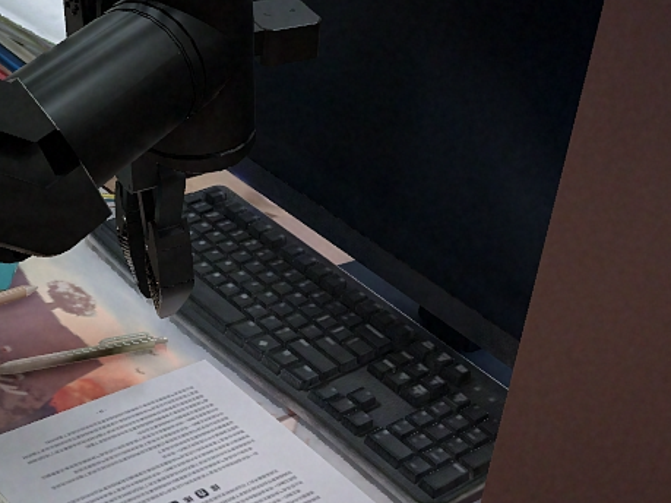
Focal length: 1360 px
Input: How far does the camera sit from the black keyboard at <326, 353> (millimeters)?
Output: 1074 mm.
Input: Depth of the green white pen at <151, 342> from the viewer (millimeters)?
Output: 1080 mm.
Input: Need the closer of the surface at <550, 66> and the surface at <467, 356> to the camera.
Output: The surface at <550, 66>.
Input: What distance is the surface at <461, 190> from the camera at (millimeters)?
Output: 1029 mm.
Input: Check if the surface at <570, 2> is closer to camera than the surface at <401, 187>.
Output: Yes.
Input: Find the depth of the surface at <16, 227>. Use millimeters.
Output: 596 mm.
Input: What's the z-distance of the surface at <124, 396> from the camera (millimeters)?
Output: 1011 mm.
